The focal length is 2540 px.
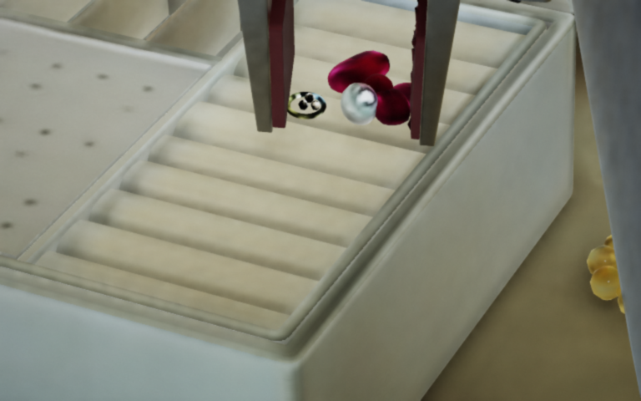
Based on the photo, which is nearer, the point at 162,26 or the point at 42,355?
the point at 42,355

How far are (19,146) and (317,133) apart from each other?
2.98 inches

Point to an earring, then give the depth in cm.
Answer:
(369, 73), 59.4 cm

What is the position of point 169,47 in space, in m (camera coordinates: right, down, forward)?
(-0.040, -0.041, 0.682)

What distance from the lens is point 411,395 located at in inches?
25.05

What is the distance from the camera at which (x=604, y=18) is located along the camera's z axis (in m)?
0.25

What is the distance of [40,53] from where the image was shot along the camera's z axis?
68.3 cm

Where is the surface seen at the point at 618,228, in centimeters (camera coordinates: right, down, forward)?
(2.9, 0.3, 24.7)

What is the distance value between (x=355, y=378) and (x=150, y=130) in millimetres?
92

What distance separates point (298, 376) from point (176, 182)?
81 millimetres

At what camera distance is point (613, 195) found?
247 mm

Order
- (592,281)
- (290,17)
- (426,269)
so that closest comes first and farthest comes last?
(290,17), (426,269), (592,281)

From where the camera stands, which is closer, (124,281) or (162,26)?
(124,281)

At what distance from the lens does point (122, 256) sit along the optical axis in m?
0.60

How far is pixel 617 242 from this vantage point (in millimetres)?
248

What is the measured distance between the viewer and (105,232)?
2.011ft

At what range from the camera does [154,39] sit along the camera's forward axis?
27.11 inches

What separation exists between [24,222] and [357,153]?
0.09m
